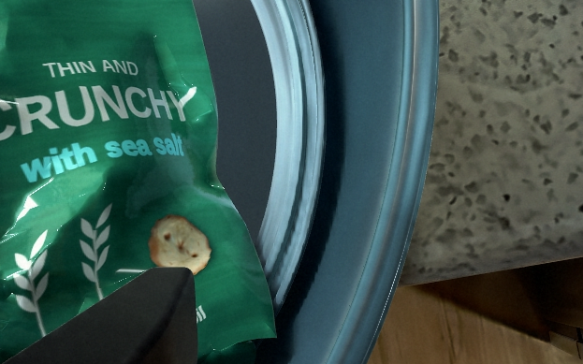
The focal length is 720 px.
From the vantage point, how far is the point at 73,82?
17.7 cm

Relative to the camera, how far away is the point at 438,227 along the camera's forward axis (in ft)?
0.813

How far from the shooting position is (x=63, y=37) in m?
0.183

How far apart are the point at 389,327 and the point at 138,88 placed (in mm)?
954

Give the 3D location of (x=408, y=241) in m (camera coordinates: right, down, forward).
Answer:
(0.020, 0.010, 0.123)

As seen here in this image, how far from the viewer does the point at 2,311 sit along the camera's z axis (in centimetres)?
15.5

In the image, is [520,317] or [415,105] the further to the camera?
[520,317]

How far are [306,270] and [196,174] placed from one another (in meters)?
0.042

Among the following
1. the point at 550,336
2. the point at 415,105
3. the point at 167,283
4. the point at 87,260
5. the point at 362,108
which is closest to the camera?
the point at 167,283

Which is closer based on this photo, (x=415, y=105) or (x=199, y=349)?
(x=415, y=105)

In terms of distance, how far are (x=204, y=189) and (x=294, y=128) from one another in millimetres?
31

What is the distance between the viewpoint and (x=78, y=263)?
162mm

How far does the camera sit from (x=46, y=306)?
15.8 centimetres

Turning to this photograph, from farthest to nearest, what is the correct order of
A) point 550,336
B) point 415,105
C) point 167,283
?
1. point 550,336
2. point 415,105
3. point 167,283

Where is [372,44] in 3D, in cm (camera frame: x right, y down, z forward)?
(2.0, -3.4, 17.5)

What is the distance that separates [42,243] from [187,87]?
0.216ft

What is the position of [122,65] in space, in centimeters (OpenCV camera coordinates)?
(-4.5, -3.1, 18.9)

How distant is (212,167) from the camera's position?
0.689 ft

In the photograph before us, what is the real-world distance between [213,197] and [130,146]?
3.1cm

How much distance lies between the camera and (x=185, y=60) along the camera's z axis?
0.671 feet

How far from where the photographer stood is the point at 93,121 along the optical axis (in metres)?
0.176

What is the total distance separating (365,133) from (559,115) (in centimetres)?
9.9

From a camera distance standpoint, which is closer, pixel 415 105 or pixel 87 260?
pixel 415 105
